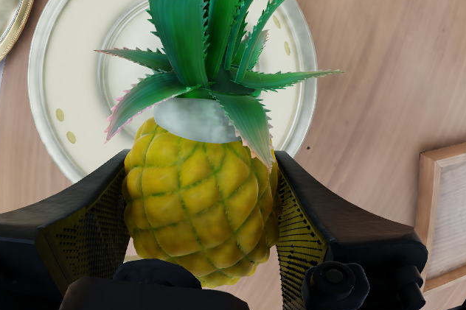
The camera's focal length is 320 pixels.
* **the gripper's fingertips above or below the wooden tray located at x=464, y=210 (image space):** above
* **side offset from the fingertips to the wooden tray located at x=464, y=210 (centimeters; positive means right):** +25.0
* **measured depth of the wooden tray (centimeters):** 25.2
